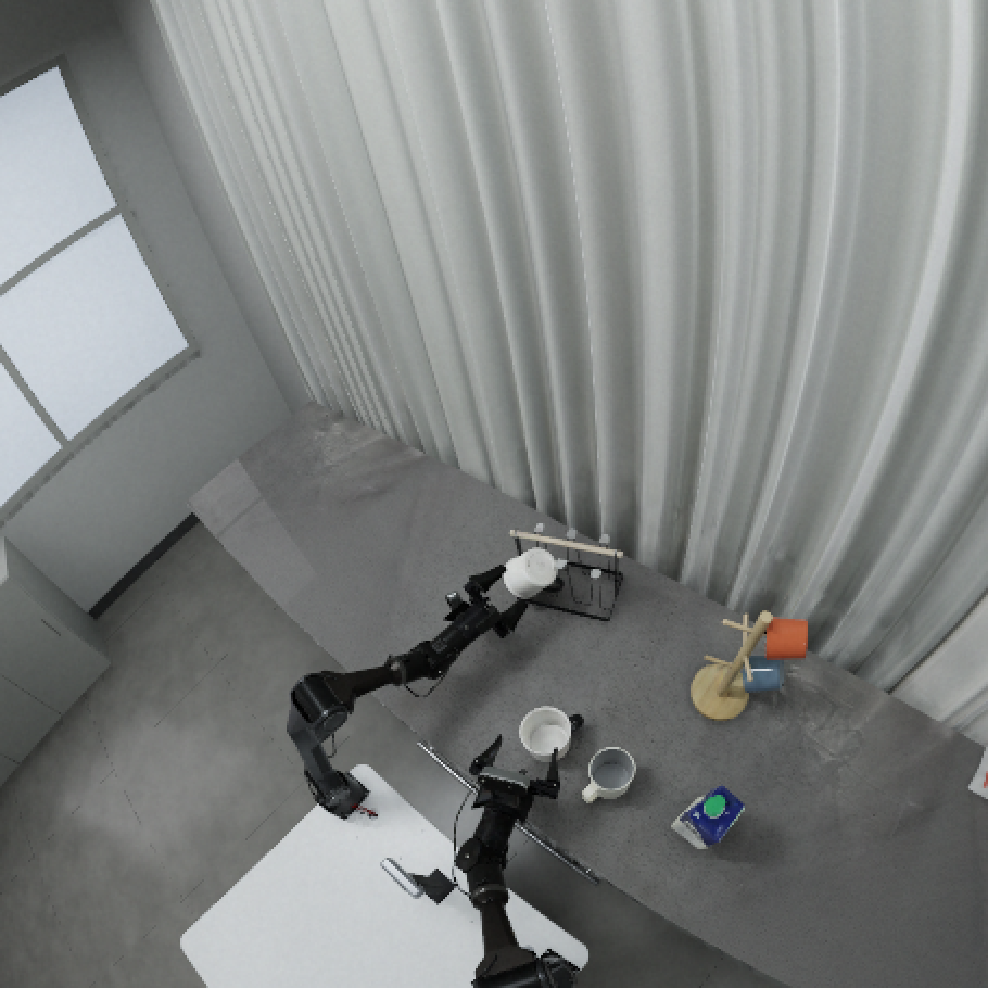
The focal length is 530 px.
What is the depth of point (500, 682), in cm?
110.9
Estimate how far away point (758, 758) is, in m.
0.876
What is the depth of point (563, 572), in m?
1.263
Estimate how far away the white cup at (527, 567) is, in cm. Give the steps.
Physical size ≈ 8.7 cm
Opposite edges: (522, 554), (537, 592)
Size in the image = √((537 − 522)² + (592 − 554)²) = 41 px
Depth = focal length × physical size / size in the image = 530 × 8.7 / 41 = 112.5 cm
